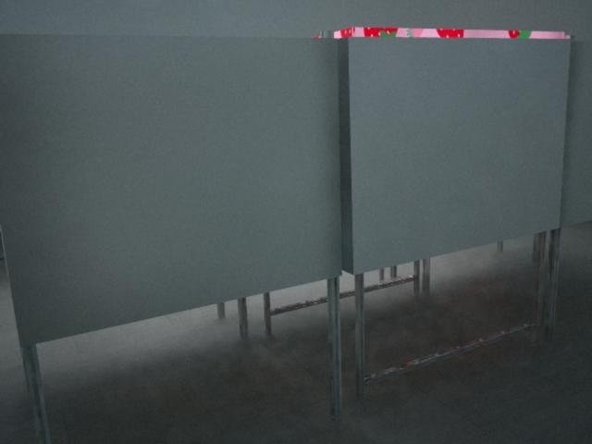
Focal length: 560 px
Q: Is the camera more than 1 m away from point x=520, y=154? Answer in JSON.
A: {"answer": true}
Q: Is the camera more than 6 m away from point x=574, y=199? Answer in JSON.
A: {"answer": false}
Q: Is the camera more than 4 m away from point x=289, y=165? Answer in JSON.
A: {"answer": false}
